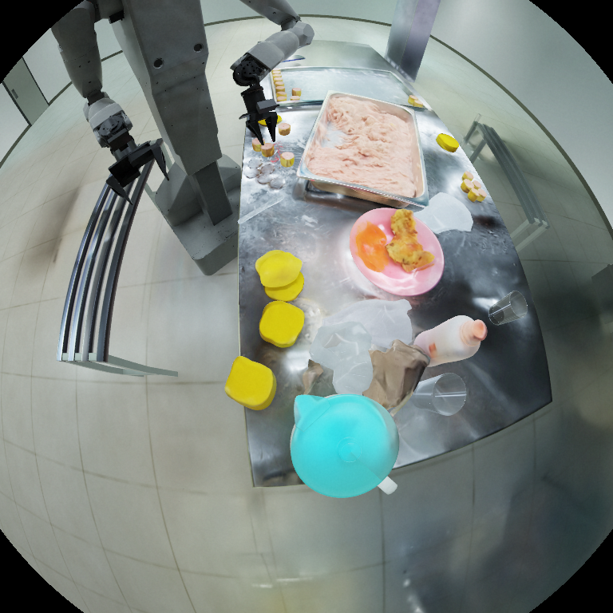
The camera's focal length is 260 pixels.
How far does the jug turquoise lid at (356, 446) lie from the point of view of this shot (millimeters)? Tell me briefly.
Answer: Around 267 millimeters.
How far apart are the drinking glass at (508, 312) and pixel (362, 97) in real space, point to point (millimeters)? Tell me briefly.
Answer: Straight line: 836 millimeters.
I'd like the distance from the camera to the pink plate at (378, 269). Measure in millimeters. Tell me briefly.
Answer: Maybe 547 millimeters.
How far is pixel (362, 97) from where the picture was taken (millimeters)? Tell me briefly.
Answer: Somewhere near 708 millimeters.
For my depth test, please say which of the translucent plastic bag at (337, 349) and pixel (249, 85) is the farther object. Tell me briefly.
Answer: pixel (249, 85)
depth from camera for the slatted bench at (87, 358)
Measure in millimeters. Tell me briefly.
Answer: 638 millimeters, roughly.
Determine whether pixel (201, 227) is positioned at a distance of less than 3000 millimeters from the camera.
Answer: Yes.
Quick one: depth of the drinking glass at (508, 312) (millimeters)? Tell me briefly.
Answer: The depth is 457 millimeters.
